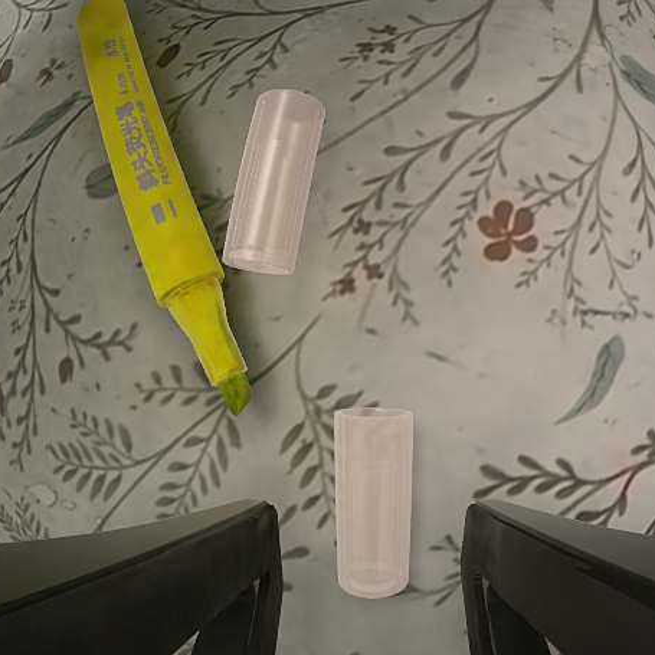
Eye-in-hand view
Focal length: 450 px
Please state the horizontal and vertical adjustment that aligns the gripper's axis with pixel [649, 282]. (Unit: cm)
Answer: right: 7, then up: 4
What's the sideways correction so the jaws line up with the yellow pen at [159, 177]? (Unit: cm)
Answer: left: 4
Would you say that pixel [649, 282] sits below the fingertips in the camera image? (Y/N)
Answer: N
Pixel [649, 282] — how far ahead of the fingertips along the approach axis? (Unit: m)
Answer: 0.04
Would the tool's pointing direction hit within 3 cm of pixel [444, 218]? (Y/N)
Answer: N
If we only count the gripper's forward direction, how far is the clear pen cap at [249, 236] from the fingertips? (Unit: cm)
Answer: 2
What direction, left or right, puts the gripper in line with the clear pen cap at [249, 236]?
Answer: left
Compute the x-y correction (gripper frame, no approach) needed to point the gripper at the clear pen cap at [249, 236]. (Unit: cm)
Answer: left: 2, then up: 5
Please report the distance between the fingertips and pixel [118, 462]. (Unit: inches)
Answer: 3
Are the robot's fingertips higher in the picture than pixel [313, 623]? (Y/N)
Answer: Y
